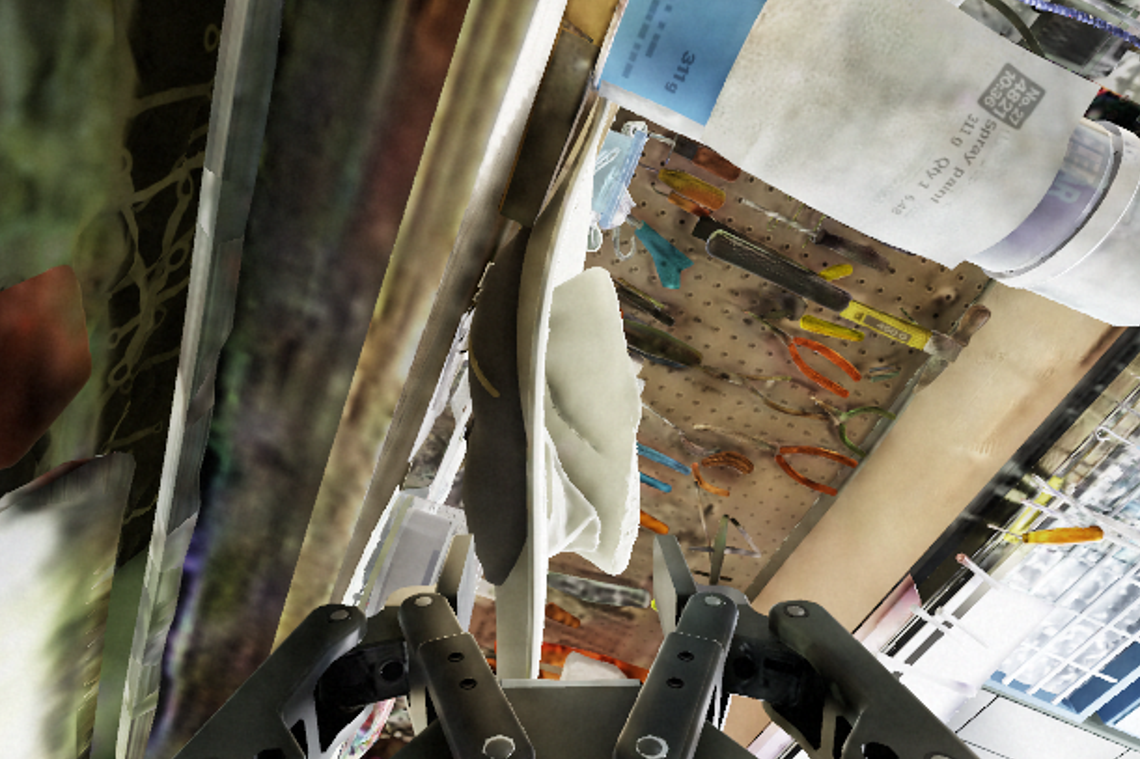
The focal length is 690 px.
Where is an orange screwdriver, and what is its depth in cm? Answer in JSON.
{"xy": [1045, 538], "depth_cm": 63.7}
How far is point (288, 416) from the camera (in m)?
0.289
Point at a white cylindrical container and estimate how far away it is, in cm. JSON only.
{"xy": [821, 49], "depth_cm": 24.8}
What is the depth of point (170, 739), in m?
0.404
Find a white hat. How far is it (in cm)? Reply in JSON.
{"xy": [549, 375], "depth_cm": 36.3}
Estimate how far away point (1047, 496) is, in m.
0.641
